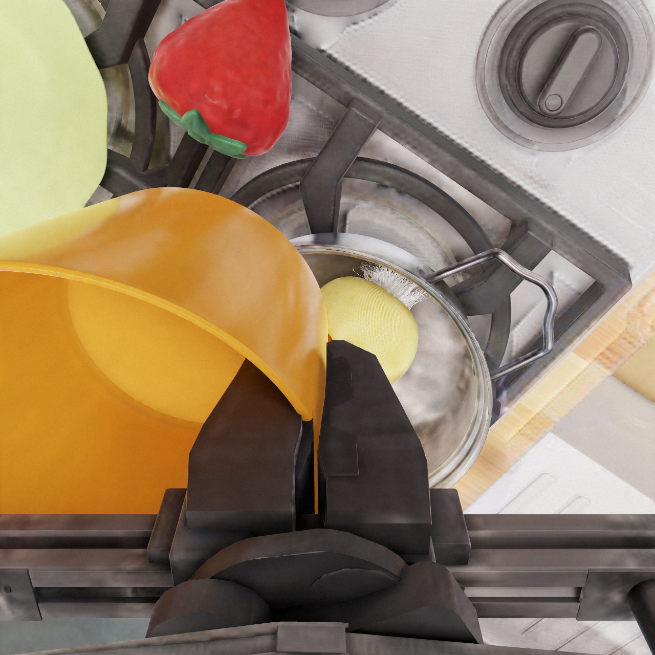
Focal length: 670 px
<question>In the left-right direction, how far is the red strawberry at pixel 213,75 from the fingers in inches?</question>
<answer>left 1.1 inches</answer>
<question>Tell me if the tool tip is pointed at the stove knob at pixel 561,77 with no more than 1 inch of miss.</question>
<answer>no</answer>
<question>What distance along the pointing axis separates the jaws from the red strawberry at pixel 213,75 in inches?</question>
<answer>about 2.9 inches</answer>
<question>In this camera frame, is the red strawberry at pixel 213,75 above or below where the gripper is pointing, i.e. should it move up or down?</question>
<answer>up</answer>
<question>How far must the end effector move forward until its tips are level with the stove knob at pixel 561,77 in inches?</question>
<answer>about 3.1 inches</answer>
